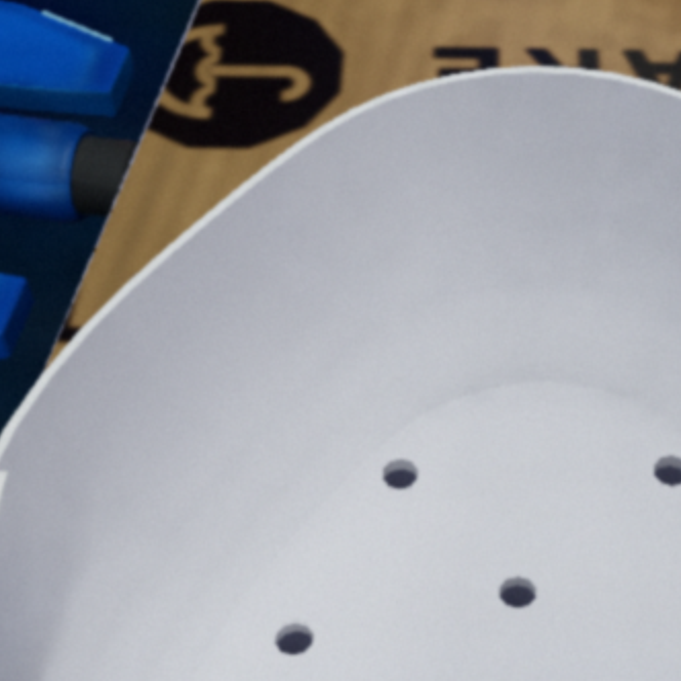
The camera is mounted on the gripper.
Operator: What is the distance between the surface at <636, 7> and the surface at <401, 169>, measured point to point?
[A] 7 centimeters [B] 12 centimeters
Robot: [B] 12 centimeters
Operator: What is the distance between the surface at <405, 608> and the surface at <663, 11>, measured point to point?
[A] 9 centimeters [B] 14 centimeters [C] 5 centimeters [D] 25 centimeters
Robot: [B] 14 centimeters
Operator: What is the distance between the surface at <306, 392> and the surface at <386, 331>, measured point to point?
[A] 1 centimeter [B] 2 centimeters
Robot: [A] 1 centimeter
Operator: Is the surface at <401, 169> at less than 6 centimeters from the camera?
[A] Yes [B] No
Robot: [B] No
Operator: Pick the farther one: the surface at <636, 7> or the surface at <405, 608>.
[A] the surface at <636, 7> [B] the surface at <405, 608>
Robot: [A] the surface at <636, 7>
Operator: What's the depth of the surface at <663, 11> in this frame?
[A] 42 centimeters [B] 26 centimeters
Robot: [B] 26 centimeters
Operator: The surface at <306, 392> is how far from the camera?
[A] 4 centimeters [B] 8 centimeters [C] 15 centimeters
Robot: [C] 15 centimeters
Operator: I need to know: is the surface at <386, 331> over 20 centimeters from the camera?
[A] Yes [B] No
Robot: [B] No
